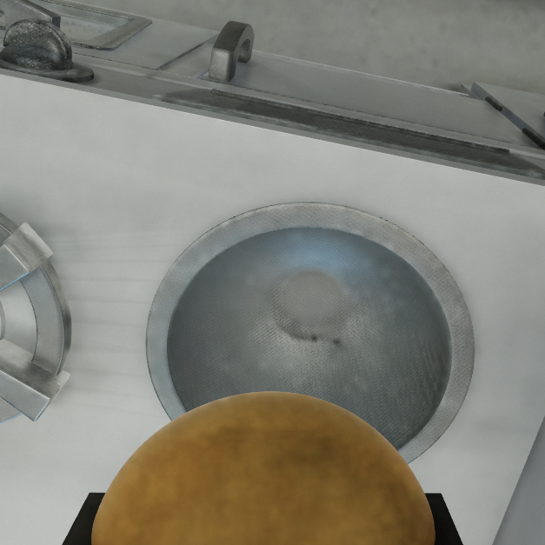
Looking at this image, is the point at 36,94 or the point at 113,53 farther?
the point at 113,53

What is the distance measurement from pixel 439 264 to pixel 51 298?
186 mm

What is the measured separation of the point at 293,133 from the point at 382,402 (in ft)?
0.547

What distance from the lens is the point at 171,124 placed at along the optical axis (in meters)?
0.310

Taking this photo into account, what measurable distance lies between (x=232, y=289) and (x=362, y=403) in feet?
0.322

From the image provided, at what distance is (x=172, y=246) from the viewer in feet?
1.093

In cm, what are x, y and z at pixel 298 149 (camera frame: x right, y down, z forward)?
(1.2, -5.4, 30.9)

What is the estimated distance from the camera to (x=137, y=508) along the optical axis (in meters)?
0.115

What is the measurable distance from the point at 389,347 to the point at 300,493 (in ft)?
0.963

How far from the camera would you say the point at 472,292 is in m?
0.330

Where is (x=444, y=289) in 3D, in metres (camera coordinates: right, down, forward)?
(0.081, 0.008, 0.328)

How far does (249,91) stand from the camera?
41.0 centimetres

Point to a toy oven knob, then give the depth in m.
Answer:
[21, 48], 0.342 m

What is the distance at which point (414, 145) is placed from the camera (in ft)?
1.128

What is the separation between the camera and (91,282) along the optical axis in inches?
13.56

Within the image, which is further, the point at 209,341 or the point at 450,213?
the point at 209,341

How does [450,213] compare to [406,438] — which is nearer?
[450,213]

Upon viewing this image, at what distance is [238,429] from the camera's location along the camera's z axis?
12.1cm
